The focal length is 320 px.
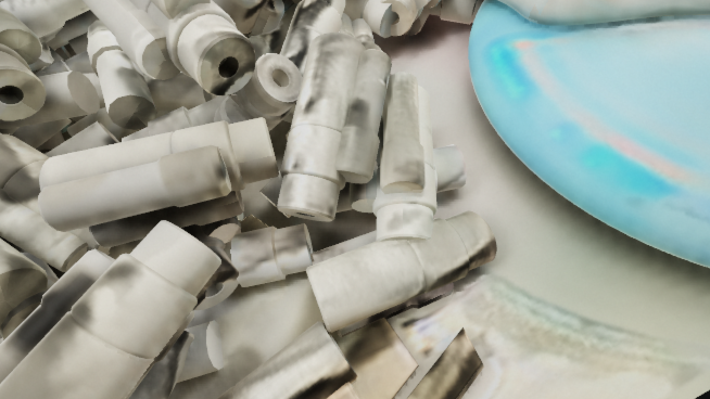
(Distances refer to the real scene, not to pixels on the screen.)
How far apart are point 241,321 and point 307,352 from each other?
30 mm

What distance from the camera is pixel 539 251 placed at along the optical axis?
12.2 centimetres

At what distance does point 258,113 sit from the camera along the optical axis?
117 mm

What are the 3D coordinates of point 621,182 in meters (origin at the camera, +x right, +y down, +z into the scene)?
(0.080, -0.005, 0.103)

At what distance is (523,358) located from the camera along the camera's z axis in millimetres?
106

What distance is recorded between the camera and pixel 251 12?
128 mm

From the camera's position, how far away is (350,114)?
10.4 centimetres

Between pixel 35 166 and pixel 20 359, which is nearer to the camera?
pixel 20 359

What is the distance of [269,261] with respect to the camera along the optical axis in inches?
4.18

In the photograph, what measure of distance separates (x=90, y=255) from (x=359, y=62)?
3.73 inches

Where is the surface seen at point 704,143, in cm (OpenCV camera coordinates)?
(10.5, -1.7, 10.5)

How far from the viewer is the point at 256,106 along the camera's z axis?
11.5 cm

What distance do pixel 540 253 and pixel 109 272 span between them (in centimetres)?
13.3

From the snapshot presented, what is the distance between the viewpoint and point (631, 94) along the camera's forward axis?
11.6 centimetres

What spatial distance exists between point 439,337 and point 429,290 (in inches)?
0.75

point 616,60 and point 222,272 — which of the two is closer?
point 222,272

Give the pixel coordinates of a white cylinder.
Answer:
(76, 351)

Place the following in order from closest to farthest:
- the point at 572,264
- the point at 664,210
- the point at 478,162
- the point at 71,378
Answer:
the point at 71,378 < the point at 664,210 < the point at 572,264 < the point at 478,162
